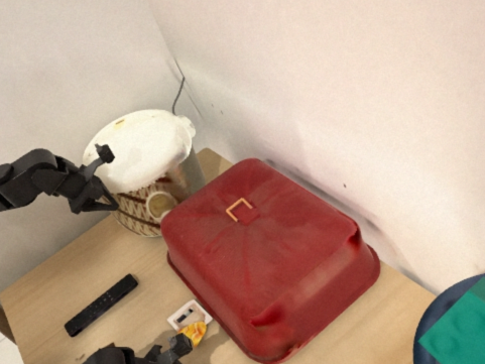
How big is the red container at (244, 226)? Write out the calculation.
Actual span ≈ 41.0 cm
Edge pixels: (210, 181), (330, 323)
Span in pixels = √((330 - 210)² + (323 - 181)²) = 186 px
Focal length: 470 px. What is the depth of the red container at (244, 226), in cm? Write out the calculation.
Distance = focal length × actual span / span in pixels = 470 × 41.0 / 186 = 103.6 cm
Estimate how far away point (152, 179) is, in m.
1.07
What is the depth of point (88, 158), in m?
1.12
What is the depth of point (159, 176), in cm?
107.0
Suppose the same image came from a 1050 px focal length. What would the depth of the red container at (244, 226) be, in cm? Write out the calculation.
Distance = focal length × actual span / span in pixels = 1050 × 41.0 / 186 = 231.5 cm
